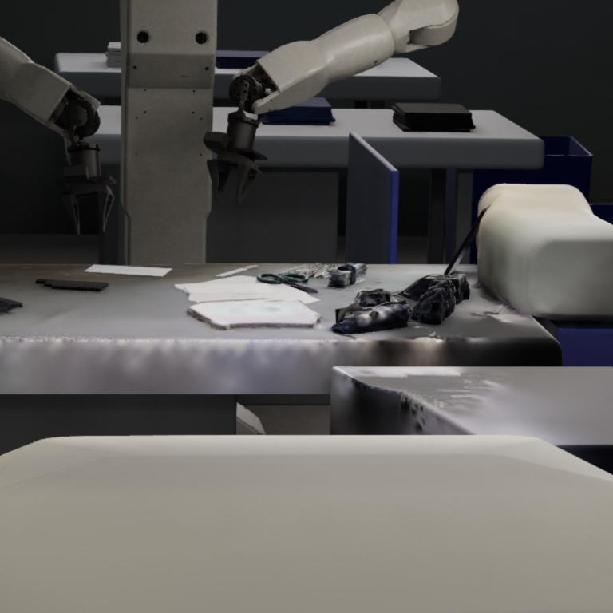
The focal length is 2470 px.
the beige rounded block at column 551, row 226 vs the upright rectangular panel at column 373, row 226 nearer: The beige rounded block.
closer one (the green handled scissors at column 294, row 282, the surface at column 377, row 493): The surface at column 377, row 493.
the surface at column 144, row 179 depth: 5.19 m.
the green handled scissors at column 294, row 282 ↔ the upright rectangular panel at column 373, row 226 distance: 1.30 m.
the surface at column 549, row 224 depth: 4.53 m.
